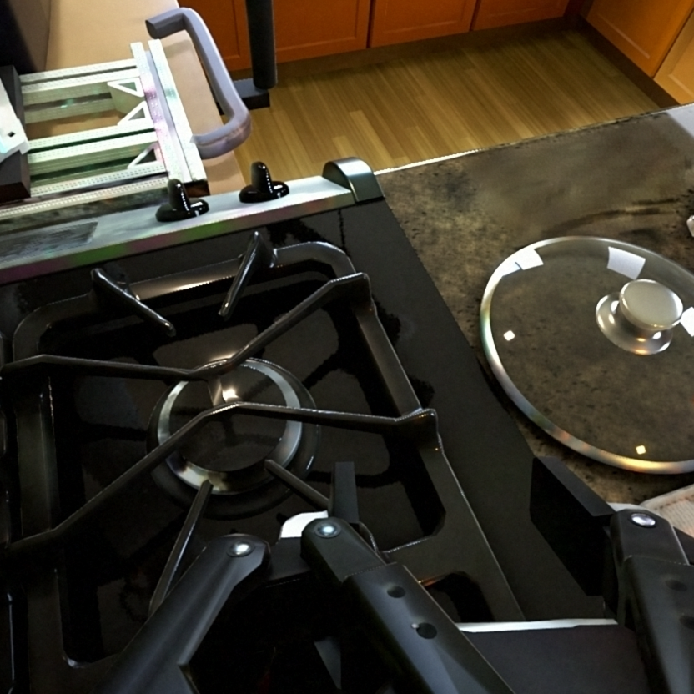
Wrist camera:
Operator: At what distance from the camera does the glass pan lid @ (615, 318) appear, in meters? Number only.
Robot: 0.345
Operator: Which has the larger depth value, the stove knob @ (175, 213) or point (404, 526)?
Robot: stove knob @ (175, 213)
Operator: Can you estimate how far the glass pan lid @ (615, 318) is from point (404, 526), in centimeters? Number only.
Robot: 19.4
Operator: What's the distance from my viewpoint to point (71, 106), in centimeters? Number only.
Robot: 62.4
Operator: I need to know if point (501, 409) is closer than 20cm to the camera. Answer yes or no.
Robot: no
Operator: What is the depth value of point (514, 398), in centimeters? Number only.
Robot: 33.6
